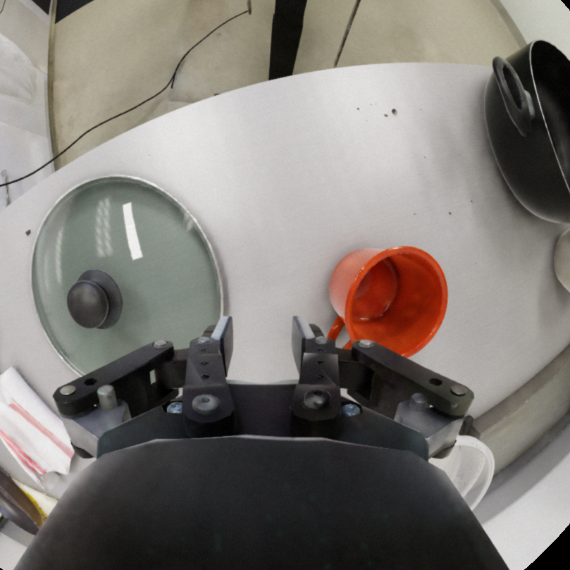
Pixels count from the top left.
the black pot at 527,142 or the grey rectangular slab at 528,410 farther away	the grey rectangular slab
the point at 176,178 distance from viewpoint	0.24 m
the red cup at 382,292 depth (from camera)	0.27 m
distance camera to the point at 237,490	0.02 m
